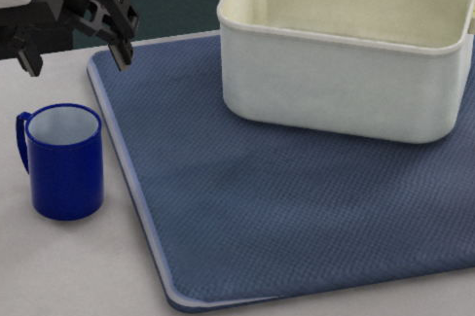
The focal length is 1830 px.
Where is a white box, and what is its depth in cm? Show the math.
Position in the image: (374, 50)
Edges: (219, 21), (471, 52)
Size in the image = √((471 − 219)² + (52 − 21)²) = 254 px
Actual size ≈ 25.6 cm
Depth = focal length × actual size ÷ size in the image = 1830 × 25.6 ÷ 254 = 184.4 cm
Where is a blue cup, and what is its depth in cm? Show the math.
Position in the image: (46, 158)
Edges: (57, 104), (62, 220)
Size in the image = √((62 − 57)² + (220 − 104)²) = 116 px
Actual size ≈ 11.2 cm
Depth = focal length × actual size ÷ size in the image = 1830 × 11.2 ÷ 116 = 176.7 cm
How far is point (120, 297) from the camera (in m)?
1.665
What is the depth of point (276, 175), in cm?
178.2
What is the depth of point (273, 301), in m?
1.659
